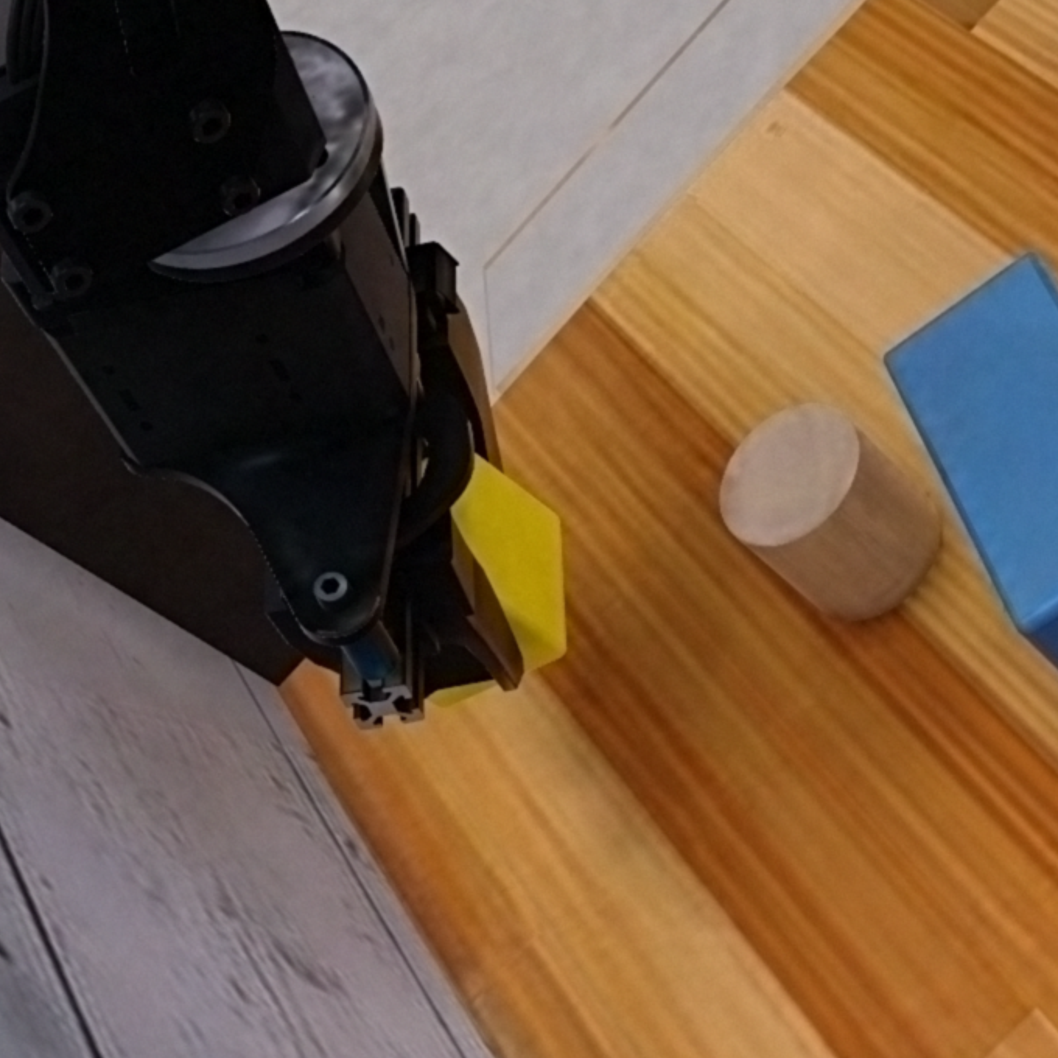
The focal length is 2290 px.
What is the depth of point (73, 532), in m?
0.452
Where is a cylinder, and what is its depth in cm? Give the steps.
Pixel: (851, 550)
Edge pixels: (748, 434), (910, 595)
Span in the image = sqrt((910 - 748)^2 + (595 - 434)^2) = 228 px
True span ≈ 4.0 cm
Depth = focal length * true span / span in the image = 2290 * 4.0 / 228 = 40.2 cm
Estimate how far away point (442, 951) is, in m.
0.437
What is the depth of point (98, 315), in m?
0.317
